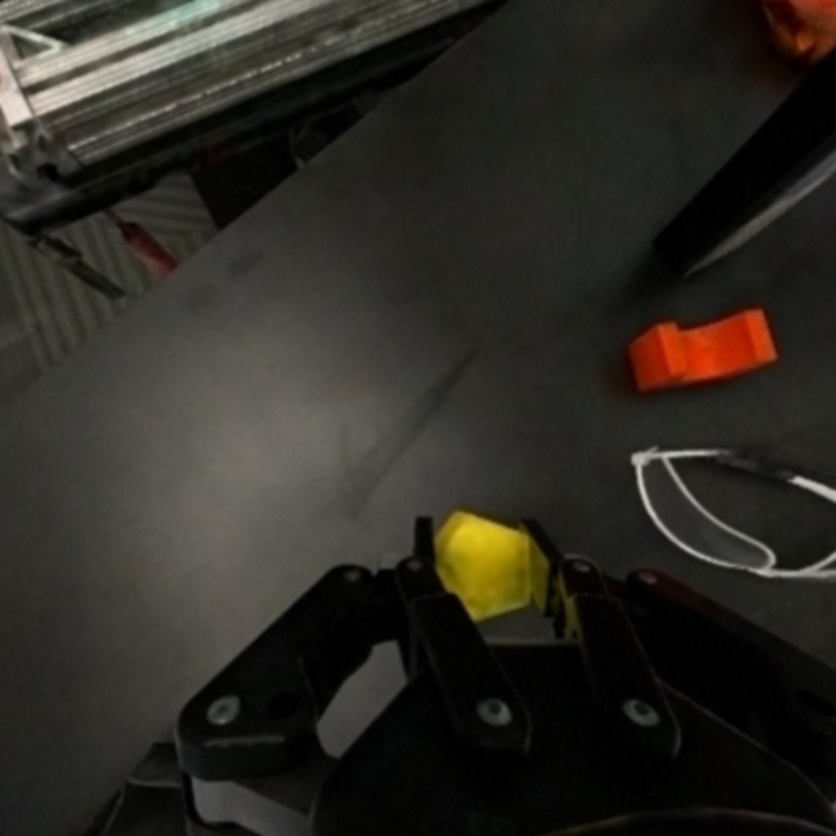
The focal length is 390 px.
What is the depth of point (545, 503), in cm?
22.2
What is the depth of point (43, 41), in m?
0.250
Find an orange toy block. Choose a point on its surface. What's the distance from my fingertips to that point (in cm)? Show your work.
Where the fingertips would meet: pixel (474, 541), depth ≈ 16.9 cm
Orange toy block: pixel (650, 359), depth ≈ 21.9 cm
Forward = object depth − fingertip depth = 21.9 − 16.9 = 5.0 cm
Right of the fingertips ≈ 10.5 cm
Down from the fingertips ≈ -8.8 cm
Straight-line distance = √(forward² + right² + down²) = √(5.0² + 10.5² + (-8.8)²) = 14.6 cm
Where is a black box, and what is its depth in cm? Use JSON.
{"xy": [804, 134], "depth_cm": 16.2}
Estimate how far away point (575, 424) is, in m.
0.230
